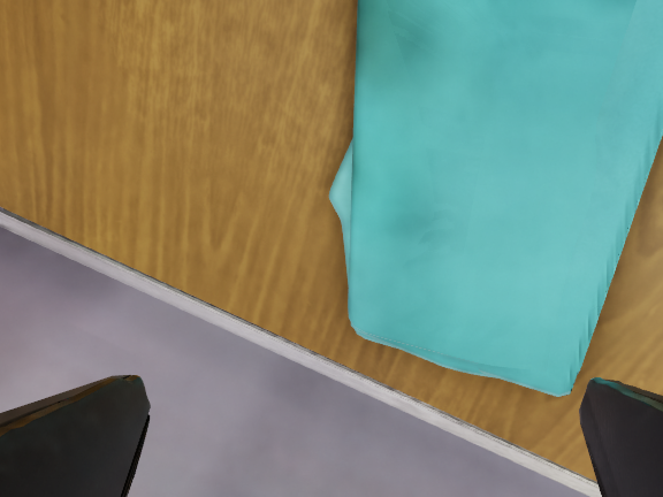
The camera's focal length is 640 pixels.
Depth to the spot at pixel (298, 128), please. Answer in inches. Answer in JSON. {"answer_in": 9.7}
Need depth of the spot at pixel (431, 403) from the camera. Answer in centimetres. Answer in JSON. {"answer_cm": 29.7}
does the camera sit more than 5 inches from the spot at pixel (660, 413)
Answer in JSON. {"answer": false}
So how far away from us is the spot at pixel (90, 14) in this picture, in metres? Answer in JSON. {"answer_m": 0.253}
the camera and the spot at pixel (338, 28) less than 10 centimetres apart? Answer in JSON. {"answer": false}
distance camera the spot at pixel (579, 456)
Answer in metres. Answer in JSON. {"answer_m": 0.283}
